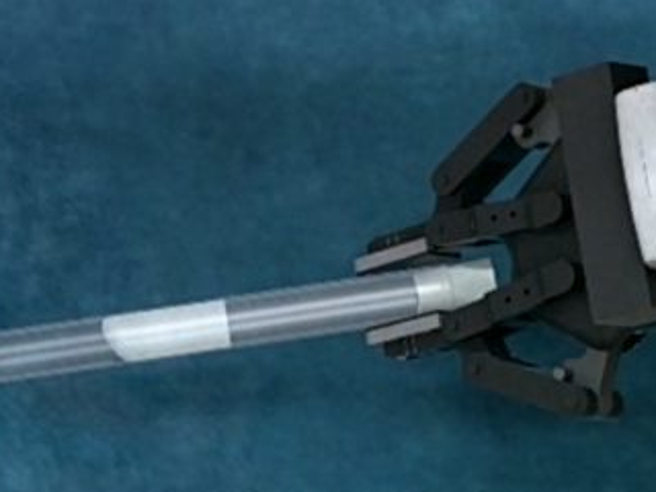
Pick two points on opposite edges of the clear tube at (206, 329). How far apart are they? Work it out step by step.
Physical span ≈ 2.0 cm
Edges: (202, 301), (210, 352)
Span in the image = √((210 - 202)² + (352 - 301)²) = 52 px
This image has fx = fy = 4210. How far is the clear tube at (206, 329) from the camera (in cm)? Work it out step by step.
Distance from the camera = focal length · physical span / span in the image = 4210 · 2.0 / 52 = 161.9 cm
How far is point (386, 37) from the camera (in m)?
1.748
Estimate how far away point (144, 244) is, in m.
1.719
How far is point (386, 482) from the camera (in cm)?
168.6
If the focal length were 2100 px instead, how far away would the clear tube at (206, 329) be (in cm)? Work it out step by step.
Distance from the camera = focal length · physical span / span in the image = 2100 · 2.0 / 52 = 80.8 cm
